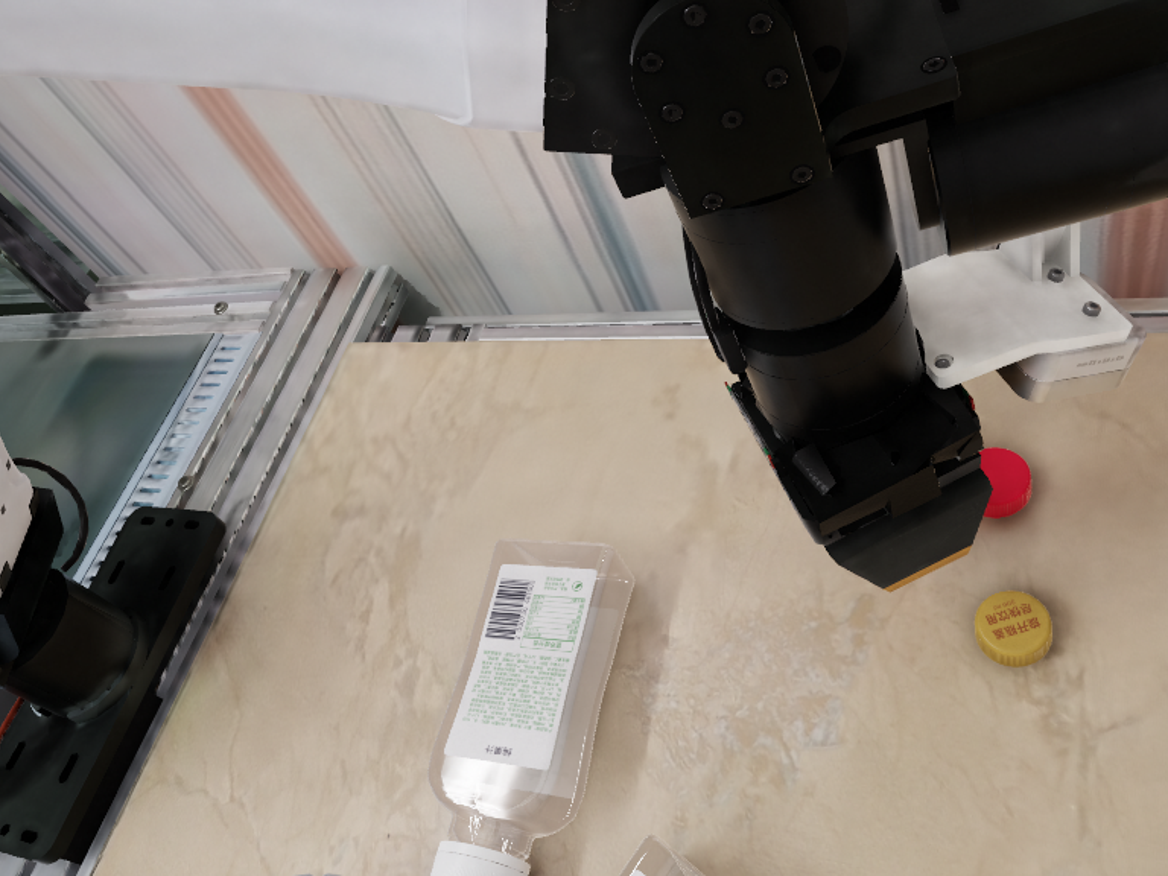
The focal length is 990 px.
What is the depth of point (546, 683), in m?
0.435
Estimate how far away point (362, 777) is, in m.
0.484
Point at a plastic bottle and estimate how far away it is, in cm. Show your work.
Location: (540, 631)
Edge pixels: (457, 679), (597, 718)
Span in the image = sqrt((597 - 457)^2 + (718 - 679)^2) = 145 px
Actual span: about 6.6 cm
Distance from the camera = focal length * actual span / span in the image = 990 * 6.6 / 145 = 45.1 cm
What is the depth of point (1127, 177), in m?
0.243
